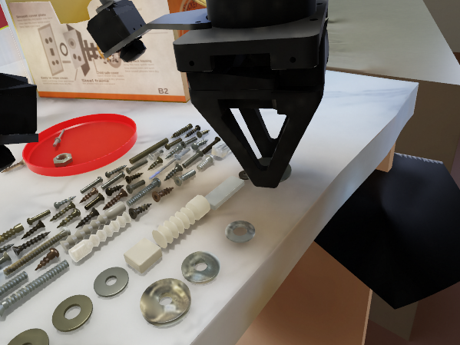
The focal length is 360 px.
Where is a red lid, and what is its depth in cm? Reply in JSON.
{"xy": [98, 150], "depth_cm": 32.8}
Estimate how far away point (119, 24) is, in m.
0.211
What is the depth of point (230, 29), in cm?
17.4
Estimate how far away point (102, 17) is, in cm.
21.2
